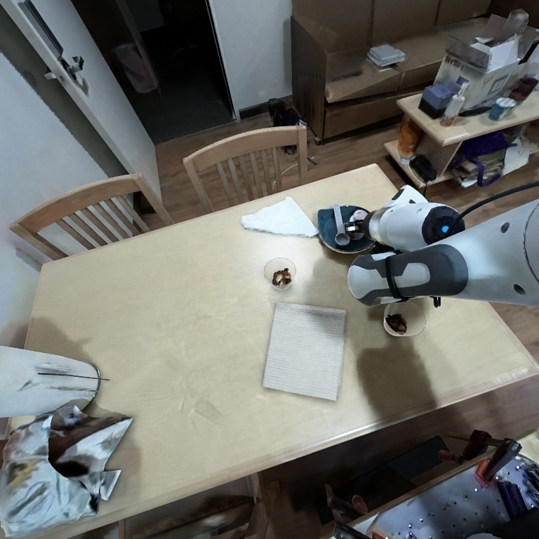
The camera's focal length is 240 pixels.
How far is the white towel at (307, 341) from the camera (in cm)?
58.0
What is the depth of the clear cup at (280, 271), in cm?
71.2
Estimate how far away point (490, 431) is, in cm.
109.1
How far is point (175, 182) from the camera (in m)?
2.164
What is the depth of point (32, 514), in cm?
44.7
